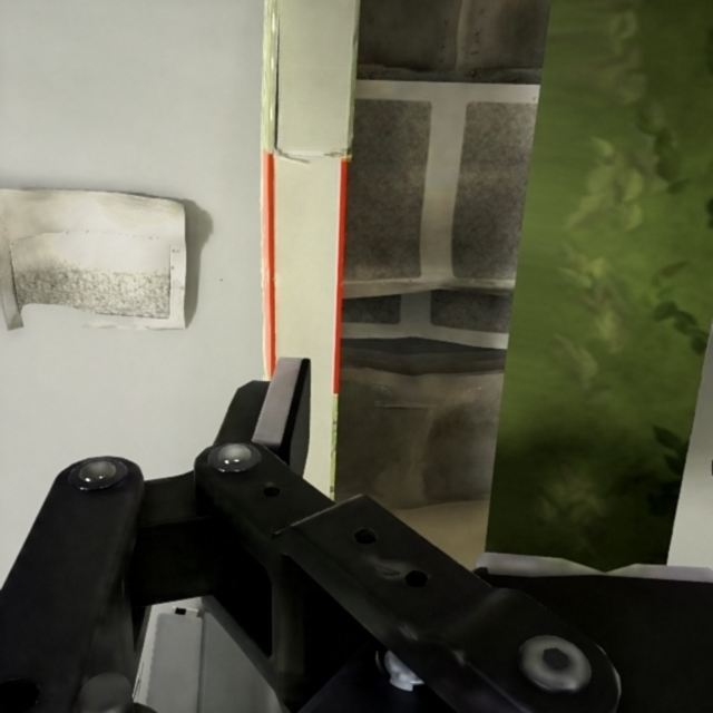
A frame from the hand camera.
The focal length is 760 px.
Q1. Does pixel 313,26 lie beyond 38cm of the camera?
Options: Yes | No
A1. No

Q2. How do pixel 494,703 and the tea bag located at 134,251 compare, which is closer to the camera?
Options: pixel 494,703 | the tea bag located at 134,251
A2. pixel 494,703

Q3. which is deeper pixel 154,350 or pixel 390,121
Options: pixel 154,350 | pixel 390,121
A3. pixel 154,350

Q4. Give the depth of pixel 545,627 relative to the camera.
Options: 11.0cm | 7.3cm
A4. 7.3cm

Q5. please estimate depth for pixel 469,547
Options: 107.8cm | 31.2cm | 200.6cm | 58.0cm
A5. 31.2cm

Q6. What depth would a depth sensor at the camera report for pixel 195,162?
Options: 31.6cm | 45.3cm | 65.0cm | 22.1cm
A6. 31.6cm

